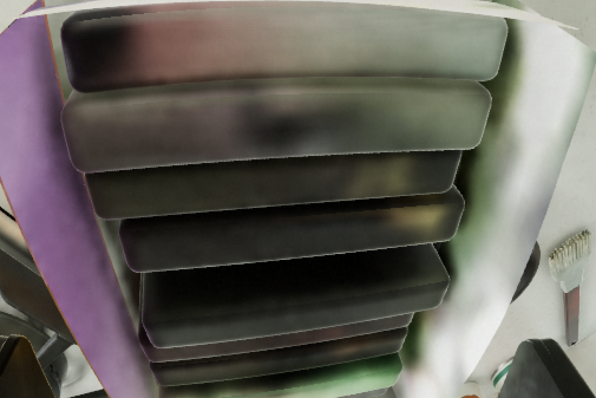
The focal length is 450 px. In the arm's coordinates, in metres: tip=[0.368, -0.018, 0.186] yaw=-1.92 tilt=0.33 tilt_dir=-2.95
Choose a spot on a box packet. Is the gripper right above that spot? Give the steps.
Box packet: pixel (426, 109)
Going straight down, the gripper lands at: (232, 119)
Gap right in the picture ≈ 0.030 m
Gap up in the picture ≈ 0.041 m
Picture right, in the arm's axes = (cos(yaw), sin(yaw)) = (cos(-1.92), sin(-1.92)) = (-0.342, -0.940)
Picture up, in the arm's axes = (-sin(yaw), cos(yaw)) = (0.940, -0.342)
Move = gap right * picture right + gap up * picture up = 0.030 * (-0.342, -0.940) + 0.041 * (0.940, -0.342) = (0.028, -0.042) m
New position = tip + move = (0.368, -0.018) + (0.028, -0.042) = (0.396, -0.060) m
Length of the move = sqrt(0.028^2 + (-0.042)^2) = 0.050 m
Lined up (within 0.02 m)? 0.050 >= 0.02, so no
